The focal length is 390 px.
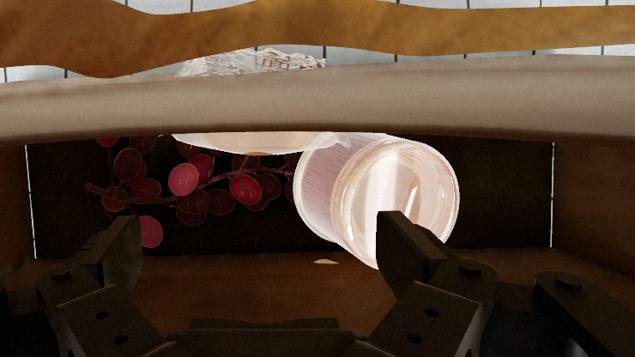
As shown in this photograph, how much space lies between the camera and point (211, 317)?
20.4 cm

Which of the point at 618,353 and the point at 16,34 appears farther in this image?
the point at 618,353

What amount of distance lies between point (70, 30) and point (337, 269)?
0.217m

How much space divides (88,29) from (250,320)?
0.164 metres

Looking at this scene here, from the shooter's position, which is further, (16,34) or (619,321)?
(619,321)

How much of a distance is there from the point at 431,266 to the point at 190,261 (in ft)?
0.674

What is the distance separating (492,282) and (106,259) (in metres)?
0.097

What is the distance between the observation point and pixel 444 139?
0.311 metres

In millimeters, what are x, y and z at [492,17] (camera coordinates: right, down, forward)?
(46, -46, 118)

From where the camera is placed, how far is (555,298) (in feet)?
0.329

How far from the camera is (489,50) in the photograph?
10.9cm

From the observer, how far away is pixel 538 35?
103mm

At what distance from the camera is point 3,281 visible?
0.282ft

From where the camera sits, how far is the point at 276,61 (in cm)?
25.4

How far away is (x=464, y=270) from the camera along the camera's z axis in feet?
0.350

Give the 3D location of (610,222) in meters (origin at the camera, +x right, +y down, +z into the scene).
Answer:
(0.167, 0.022, 0.286)

